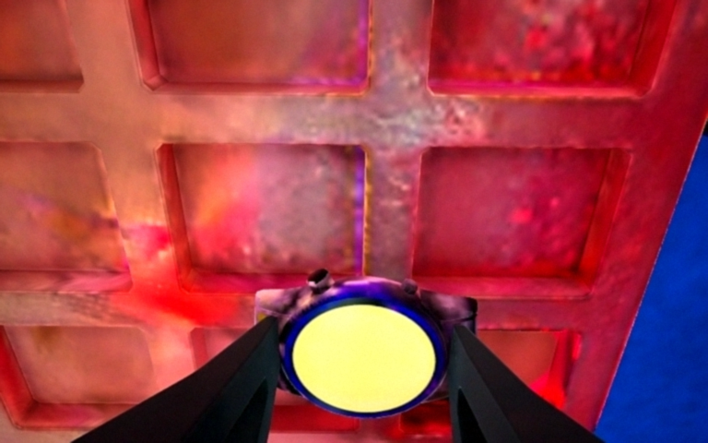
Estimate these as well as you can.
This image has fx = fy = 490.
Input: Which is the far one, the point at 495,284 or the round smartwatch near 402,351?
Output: The point at 495,284
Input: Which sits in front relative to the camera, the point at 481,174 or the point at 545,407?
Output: The point at 545,407
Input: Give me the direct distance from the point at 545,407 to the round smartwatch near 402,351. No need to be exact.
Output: Approximately 4 centimeters
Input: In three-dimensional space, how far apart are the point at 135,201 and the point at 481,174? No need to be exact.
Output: Approximately 10 centimeters
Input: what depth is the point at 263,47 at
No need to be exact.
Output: Approximately 13 centimeters
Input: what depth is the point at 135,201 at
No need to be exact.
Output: Approximately 13 centimeters
